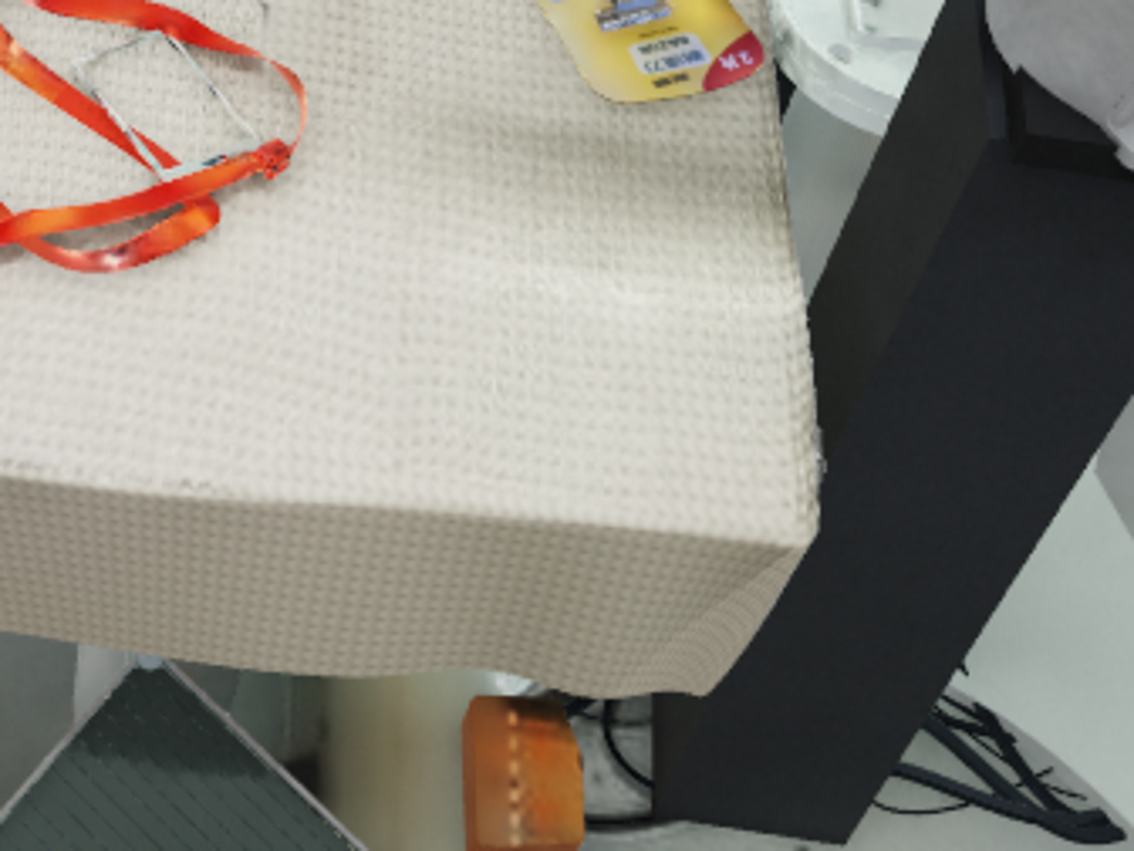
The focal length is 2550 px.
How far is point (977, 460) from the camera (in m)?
1.47
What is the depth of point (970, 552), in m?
1.54
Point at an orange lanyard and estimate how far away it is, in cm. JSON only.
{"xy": [170, 99], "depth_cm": 122.3}
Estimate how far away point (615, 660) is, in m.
1.19
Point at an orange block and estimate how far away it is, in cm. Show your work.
Pixel: (514, 741)
Endpoints: (463, 783), (583, 783)
Apparent size = 583 - 463 = 120 px
True size ~ 8.4 cm
Depth = focal length * true size / apparent size = 2550 * 8.4 / 120 = 178.5 cm
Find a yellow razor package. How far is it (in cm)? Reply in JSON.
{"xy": [663, 32], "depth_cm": 128.6}
